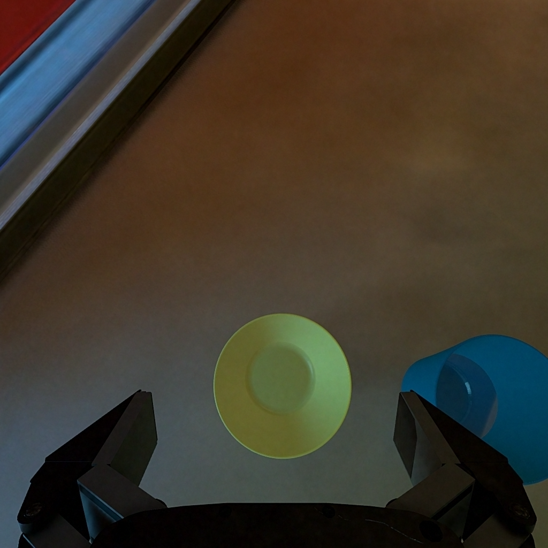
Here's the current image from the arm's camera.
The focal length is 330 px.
### What's the z-distance of the yellow plastic cup seen at (x=265, y=372) from the camera?
Its depth is about 0.269 m.

### Guess how far the spot at (x=416, y=495) is from the lens.
It's roughly 0.094 m from the lens.

### How far away does the spot at (x=442, y=435) sit from the point where this was shot?
Depth: 0.116 m.

### Between the spot at (x=473, y=523) and the spot at (x=290, y=524), which is further from where the shot was taken?
The spot at (x=473, y=523) sits farther back.

### Give me the depth of the spot at (x=443, y=506).
0.092 m or so.

